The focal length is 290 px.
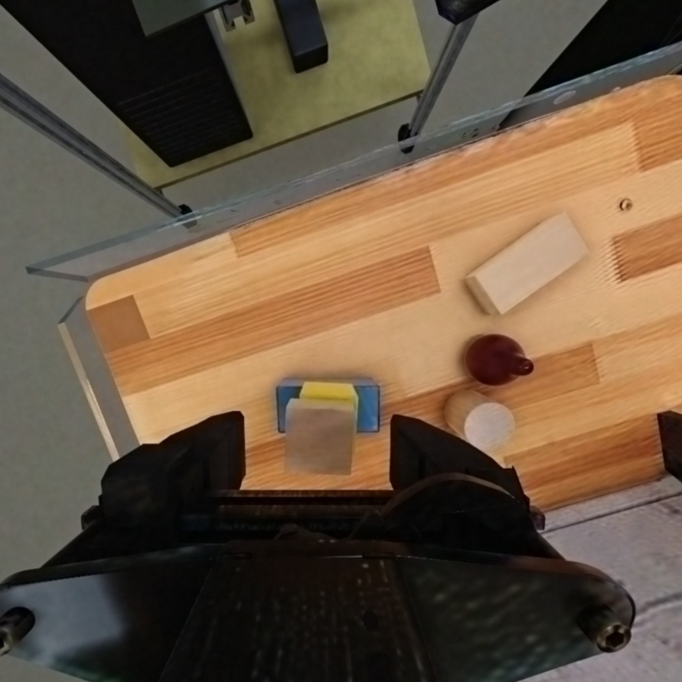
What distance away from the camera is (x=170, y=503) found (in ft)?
0.188

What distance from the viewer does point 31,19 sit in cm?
26.9

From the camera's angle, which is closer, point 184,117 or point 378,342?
point 378,342

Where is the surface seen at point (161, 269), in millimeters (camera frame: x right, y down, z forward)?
(-117, -45, 186)

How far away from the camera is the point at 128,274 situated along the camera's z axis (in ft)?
0.606

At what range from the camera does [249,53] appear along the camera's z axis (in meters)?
0.524

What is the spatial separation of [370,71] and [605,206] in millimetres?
517

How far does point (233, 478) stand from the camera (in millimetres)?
89

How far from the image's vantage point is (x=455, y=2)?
0.640 feet

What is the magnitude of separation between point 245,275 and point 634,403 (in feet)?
0.890

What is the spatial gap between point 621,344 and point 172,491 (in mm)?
263

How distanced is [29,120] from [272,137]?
1.084 feet

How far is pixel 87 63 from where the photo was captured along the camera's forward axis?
319 millimetres

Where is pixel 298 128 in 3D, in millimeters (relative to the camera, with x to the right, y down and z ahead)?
(-79, -367, 535)

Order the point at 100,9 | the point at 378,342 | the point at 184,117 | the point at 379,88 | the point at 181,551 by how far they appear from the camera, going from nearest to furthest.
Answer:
1. the point at 181,551
2. the point at 378,342
3. the point at 100,9
4. the point at 184,117
5. the point at 379,88

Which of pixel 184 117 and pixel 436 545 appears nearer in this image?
pixel 436 545

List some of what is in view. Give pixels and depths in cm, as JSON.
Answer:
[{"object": "light wooden cylinder", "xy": [483, 433], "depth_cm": 17.1}, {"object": "yellow block", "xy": [322, 392], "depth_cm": 14.3}, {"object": "light wooden block", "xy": [328, 422], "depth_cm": 12.3}]

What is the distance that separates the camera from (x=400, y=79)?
21.22 inches
